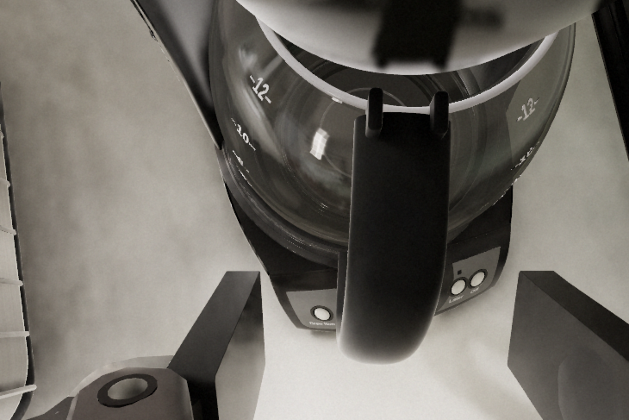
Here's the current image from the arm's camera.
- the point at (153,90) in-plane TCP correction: Left 5.5 inches, up 2.1 inches
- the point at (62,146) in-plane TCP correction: Left 8.0 inches, up 0.7 inches
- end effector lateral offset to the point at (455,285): Right 2.6 inches
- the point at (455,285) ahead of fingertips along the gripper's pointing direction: 6.9 inches
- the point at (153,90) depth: 12.9 inches
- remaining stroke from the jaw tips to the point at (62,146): 9.7 inches
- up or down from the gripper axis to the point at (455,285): Down
